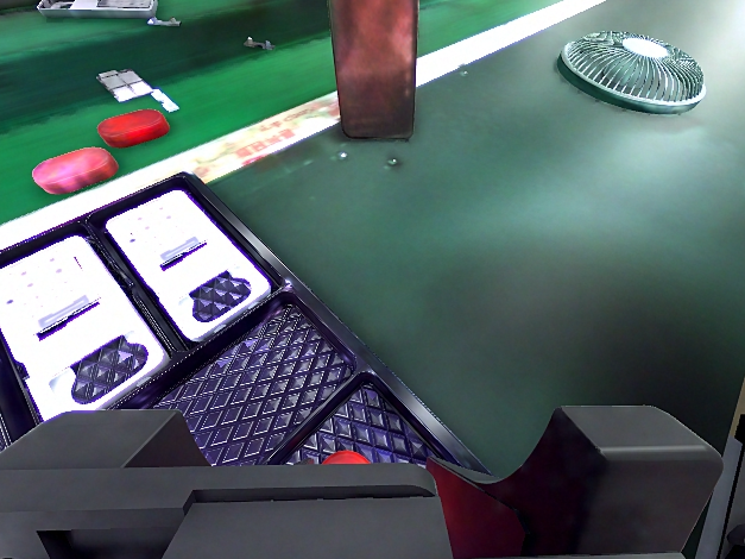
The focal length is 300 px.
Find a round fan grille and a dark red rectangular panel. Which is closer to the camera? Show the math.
Round fan grille: pixel (649, 56), depth ≈ 41.5 cm
Dark red rectangular panel: pixel (365, 105), depth ≈ 30.7 cm
Compare the depths: 30.7 < 41.5
Answer: dark red rectangular panel
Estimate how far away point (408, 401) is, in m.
0.171
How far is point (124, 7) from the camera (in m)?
0.421
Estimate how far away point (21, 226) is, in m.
0.236
